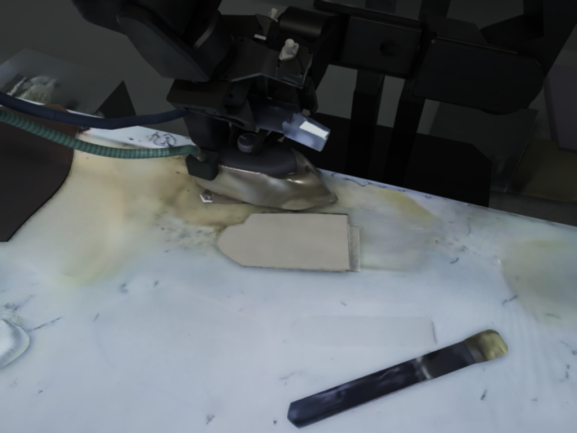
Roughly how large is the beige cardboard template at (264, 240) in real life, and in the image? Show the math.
Real size ~ 14.9 cm
Opposite edges: (219, 239), (348, 242)
Size in the image = sqrt((348 - 219)**2 + (242 - 239)**2) = 129 px
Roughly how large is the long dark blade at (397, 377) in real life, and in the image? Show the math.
Real size ~ 22.2 cm
Opposite edges: (287, 417), (503, 339)
Size in the image = sqrt((503 - 287)**2 + (417 - 339)**2) = 230 px
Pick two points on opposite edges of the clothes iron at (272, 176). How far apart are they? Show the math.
Real size ~ 18.0 cm
Opposite edges: (197, 148), (336, 201)
Size in the image = sqrt((336 - 197)**2 + (201 - 148)**2) = 149 px
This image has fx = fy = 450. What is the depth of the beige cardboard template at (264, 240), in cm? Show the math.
Distance = focal length * real size / size in the image = 450 * 14.9 / 129 = 52.0 cm
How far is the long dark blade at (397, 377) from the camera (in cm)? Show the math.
Distance = focal length * real size / size in the image = 450 * 22.2 / 230 = 43.4 cm
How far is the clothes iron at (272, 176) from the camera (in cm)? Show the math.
Distance = focal length * real size / size in the image = 450 * 18.0 / 149 = 54.4 cm
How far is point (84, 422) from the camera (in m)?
0.401
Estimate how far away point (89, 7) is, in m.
0.355
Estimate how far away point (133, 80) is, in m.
1.989
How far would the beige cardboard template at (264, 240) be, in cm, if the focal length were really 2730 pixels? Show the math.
Distance = focal length * real size / size in the image = 2730 * 14.9 / 129 = 315.3 cm
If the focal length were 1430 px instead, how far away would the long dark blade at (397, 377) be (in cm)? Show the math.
Distance = focal length * real size / size in the image = 1430 * 22.2 / 230 = 138.0 cm
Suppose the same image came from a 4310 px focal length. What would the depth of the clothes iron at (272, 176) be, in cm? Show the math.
Distance = focal length * real size / size in the image = 4310 * 18.0 / 149 = 520.7 cm
